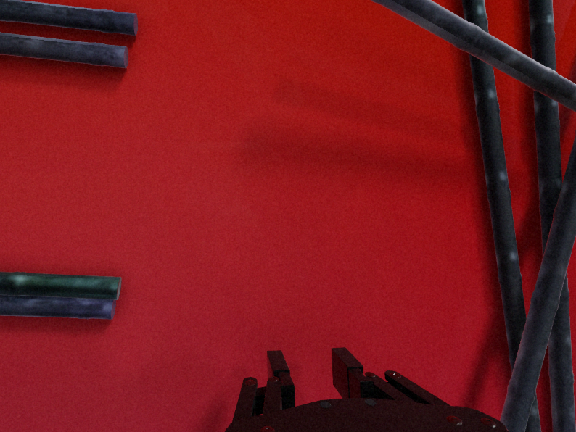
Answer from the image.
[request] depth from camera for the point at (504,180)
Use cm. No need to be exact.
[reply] around 23 cm
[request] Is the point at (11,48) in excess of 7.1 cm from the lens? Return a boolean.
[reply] true
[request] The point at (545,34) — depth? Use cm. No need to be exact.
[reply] around 22 cm
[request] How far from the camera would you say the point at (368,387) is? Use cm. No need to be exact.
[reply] around 16 cm
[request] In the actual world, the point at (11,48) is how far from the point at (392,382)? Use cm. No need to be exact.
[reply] around 24 cm
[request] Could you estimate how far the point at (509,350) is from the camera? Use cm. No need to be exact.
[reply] around 26 cm
